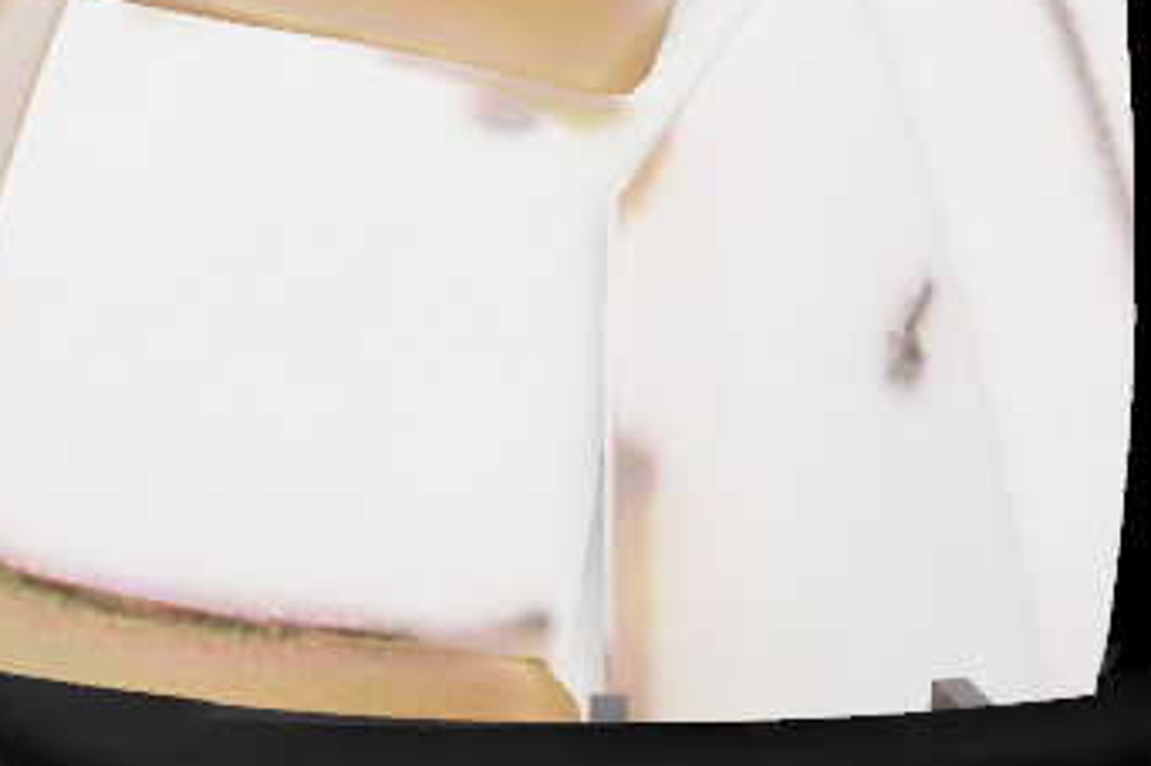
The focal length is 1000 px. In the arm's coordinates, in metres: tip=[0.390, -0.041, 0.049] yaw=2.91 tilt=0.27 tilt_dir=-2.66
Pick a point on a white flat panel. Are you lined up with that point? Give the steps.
White flat panel: at (798, 383)
Where the gripper would land: (639, 655)
Error right in the picture ≈ 0.063 m
Error up in the picture ≈ 0.092 m
Picture right, in the arm's axes = (cos(yaw), sin(yaw)) = (cos(2.91), sin(2.91)) = (-0.973, 0.230)
Picture up, in the arm's axes = (-sin(yaw), cos(yaw)) = (-0.230, -0.973)
Move = error right × picture right + error up × picture up = 0.063 × (-0.973, 0.230) + 0.092 × (-0.230, -0.973) = (-0.082, -0.075) m
Target = tip + move = (0.390, -0.041) + (-0.082, -0.075) = (0.308, -0.116) m
Length of the move = √((-0.082)² + (-0.075)²) = 0.111 m
Lined up (within 0.02 m)? 0.111 ≥ 0.02, so no
